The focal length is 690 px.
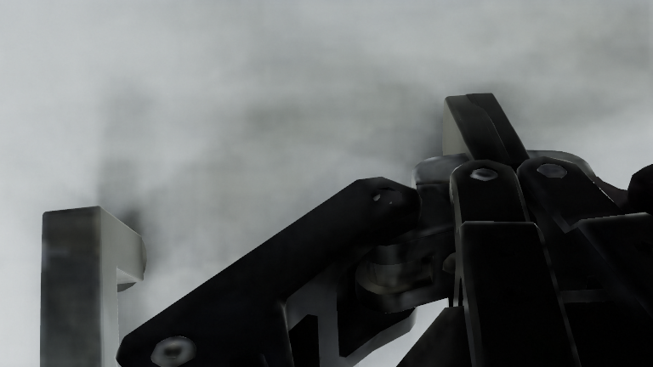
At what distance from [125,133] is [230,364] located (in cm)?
10.4

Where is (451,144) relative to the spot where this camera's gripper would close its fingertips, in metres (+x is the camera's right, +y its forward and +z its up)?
(-0.006, -0.012, -0.004)

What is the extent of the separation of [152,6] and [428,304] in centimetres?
10.6

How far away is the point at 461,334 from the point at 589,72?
11.1 cm

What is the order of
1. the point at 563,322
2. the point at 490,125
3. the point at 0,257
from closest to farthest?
the point at 563,322
the point at 490,125
the point at 0,257

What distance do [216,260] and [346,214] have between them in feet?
0.206

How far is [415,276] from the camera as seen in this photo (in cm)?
12.5

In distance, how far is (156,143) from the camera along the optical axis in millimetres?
176

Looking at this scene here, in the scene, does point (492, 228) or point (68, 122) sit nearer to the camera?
point (492, 228)

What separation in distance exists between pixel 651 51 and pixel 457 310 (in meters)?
0.117

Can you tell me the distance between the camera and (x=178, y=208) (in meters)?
0.172

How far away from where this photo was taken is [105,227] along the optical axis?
0.470 ft

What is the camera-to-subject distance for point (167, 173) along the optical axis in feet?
0.572

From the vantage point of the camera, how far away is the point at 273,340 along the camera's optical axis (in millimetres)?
90

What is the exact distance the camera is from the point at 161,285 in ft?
0.548

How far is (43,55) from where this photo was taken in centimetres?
18.3

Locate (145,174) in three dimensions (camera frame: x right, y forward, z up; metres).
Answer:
(-0.045, 0.174, 0.002)

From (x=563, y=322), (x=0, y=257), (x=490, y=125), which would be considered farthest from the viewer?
(x=0, y=257)

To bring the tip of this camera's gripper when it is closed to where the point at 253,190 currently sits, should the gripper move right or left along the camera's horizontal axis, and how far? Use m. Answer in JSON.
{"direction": "left", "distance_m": 0.052}

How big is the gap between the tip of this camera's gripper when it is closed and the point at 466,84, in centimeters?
1.6

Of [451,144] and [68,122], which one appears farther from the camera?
[68,122]

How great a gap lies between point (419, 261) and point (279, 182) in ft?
0.194

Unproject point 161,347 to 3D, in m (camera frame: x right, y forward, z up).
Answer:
(-0.021, 0.089, -0.021)

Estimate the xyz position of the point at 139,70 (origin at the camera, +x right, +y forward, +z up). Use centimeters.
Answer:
(-4.9, 18.2, 3.0)

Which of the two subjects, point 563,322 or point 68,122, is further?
point 68,122

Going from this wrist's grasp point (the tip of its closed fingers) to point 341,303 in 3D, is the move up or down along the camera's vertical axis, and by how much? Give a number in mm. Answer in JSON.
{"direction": "down", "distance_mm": 34}

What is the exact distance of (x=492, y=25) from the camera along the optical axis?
7.21 inches
